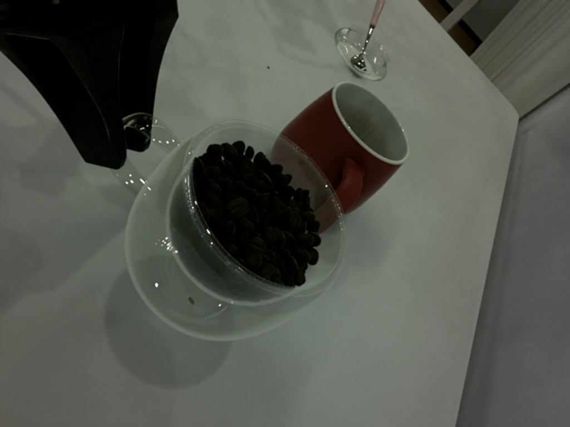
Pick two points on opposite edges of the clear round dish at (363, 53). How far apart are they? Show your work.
Real span ≈ 8.8 cm
Edge pixels: (339, 29), (385, 75)
Span in pixels = sqrt((385 - 339)^2 + (75 - 29)^2) = 65 px
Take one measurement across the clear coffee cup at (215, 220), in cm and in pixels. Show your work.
Real span ≈ 10.4 cm
Edge pixels: (124, 238), (338, 198)
Span in pixels = sqrt((338 - 124)^2 + (238 - 198)^2) = 218 px
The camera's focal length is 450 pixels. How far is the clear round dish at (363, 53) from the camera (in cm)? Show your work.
Distance = focal length * real span / span in pixels = 450 * 8.8 / 65 = 60.9 cm
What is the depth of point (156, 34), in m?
0.193
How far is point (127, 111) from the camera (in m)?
0.216
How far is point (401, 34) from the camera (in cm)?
80.1
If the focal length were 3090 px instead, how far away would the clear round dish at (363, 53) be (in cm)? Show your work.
Distance = focal length * real span / span in pixels = 3090 * 8.8 / 65 = 418.3 cm
